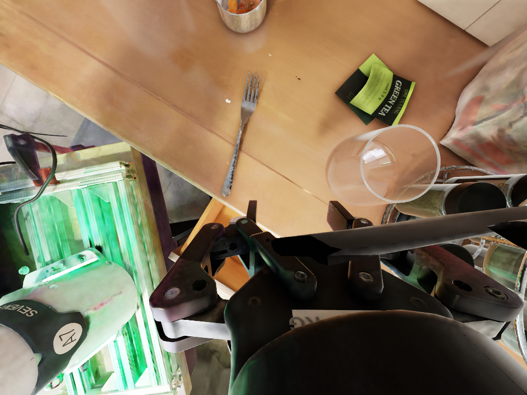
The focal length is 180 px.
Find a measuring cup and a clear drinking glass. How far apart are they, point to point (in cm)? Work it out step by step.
Measuring cup: pixel (234, 20), depth ≈ 24.5 cm
Clear drinking glass: pixel (385, 155), depth ≈ 24.3 cm
Difference across the image ≈ 27.3 cm
Depth difference = 24.5 - 24.3 = 0.2 cm
Straight-line distance = sqrt(difference across the image^2 + depth difference^2) = sqrt(27.3^2 + 0.2^2) = 27.3 cm
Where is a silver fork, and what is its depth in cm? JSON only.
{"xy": [246, 110], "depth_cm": 27.1}
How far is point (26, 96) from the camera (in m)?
1.19
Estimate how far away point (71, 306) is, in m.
0.26
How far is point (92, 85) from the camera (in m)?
0.28
